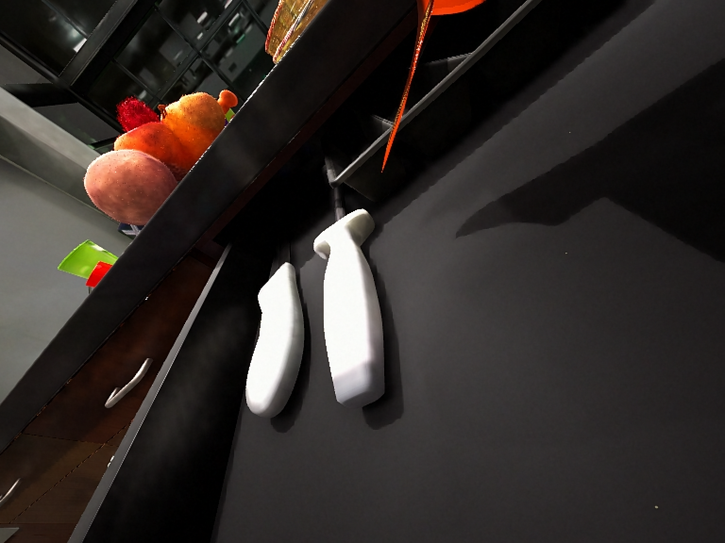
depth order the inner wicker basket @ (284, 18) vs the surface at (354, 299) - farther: the inner wicker basket @ (284, 18)
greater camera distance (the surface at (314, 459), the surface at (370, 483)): the surface at (314, 459)
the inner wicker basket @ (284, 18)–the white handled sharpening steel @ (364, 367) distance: 0.58m
